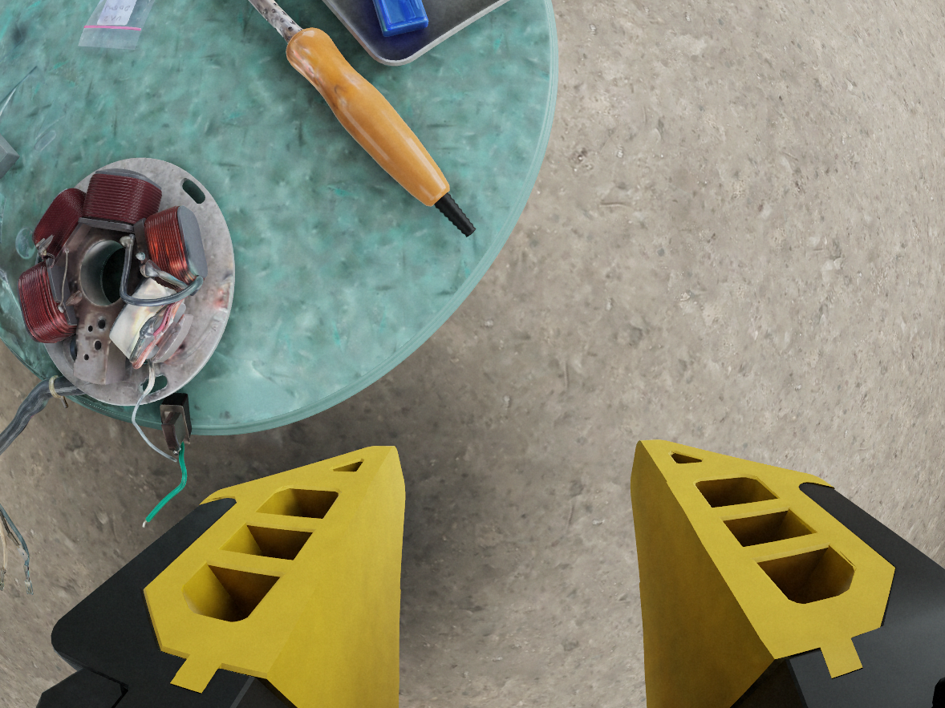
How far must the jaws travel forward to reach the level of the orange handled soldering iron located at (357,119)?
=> Around 16.5 cm to go.
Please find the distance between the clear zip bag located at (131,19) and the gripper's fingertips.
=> It measures 30.4 cm.
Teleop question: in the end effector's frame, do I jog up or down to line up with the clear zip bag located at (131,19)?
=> Move the gripper up.
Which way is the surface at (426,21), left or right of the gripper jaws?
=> It's left for the surface at (426,21).
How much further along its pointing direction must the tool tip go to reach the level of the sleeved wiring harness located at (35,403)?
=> 7.5 cm in the pointing direction.
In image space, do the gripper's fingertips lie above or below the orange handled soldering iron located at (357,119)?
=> In the picture, the gripper's fingertips are below the orange handled soldering iron located at (357,119).
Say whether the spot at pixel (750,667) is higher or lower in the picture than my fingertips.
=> The spot at pixel (750,667) is lower in the picture.
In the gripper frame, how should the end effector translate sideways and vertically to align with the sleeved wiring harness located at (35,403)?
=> It's 27.0 cm to the left and 6.5 cm down.
